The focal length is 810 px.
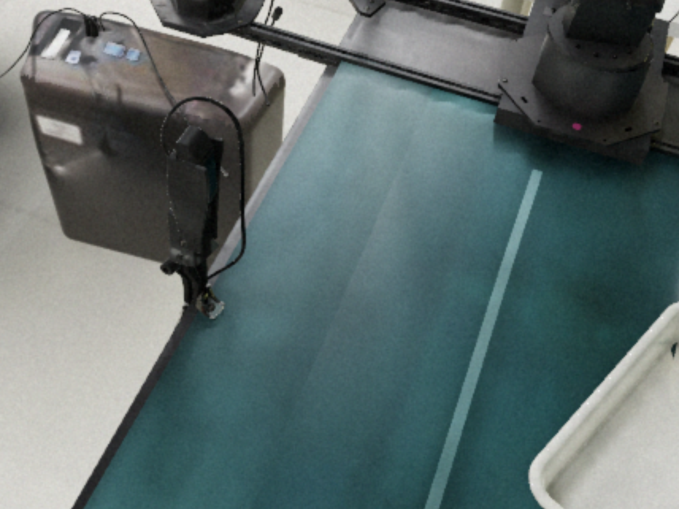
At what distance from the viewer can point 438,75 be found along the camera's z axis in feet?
3.474

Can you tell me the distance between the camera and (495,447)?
0.772 metres

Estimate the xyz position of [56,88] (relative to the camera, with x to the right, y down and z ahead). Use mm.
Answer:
(-494, -291, 1379)

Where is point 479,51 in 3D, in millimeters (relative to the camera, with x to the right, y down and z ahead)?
(195, -283, 1129)

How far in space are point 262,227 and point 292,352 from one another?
163mm

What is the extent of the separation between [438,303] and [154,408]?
313 millimetres

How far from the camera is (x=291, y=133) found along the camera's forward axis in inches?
39.48

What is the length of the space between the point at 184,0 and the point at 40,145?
23.38 inches

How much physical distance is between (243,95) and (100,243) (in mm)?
551

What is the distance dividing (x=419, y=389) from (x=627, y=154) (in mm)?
415

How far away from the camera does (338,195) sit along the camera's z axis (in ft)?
3.088

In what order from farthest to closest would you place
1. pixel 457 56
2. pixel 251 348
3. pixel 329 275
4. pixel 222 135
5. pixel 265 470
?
pixel 222 135, pixel 457 56, pixel 329 275, pixel 251 348, pixel 265 470

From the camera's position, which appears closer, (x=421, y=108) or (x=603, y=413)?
(x=603, y=413)

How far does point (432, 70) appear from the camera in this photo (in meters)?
1.096

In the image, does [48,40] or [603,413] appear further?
[48,40]

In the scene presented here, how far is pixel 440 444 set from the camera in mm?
769

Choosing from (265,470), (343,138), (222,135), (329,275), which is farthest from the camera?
(222,135)

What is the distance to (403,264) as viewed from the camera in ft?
2.922

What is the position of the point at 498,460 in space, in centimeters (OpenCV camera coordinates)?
(14.8, 19.2, 76.5)

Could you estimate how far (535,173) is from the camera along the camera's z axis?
3.245ft

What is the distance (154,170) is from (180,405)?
31.60 inches

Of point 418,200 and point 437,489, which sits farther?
point 418,200

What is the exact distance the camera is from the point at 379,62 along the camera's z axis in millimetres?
1070
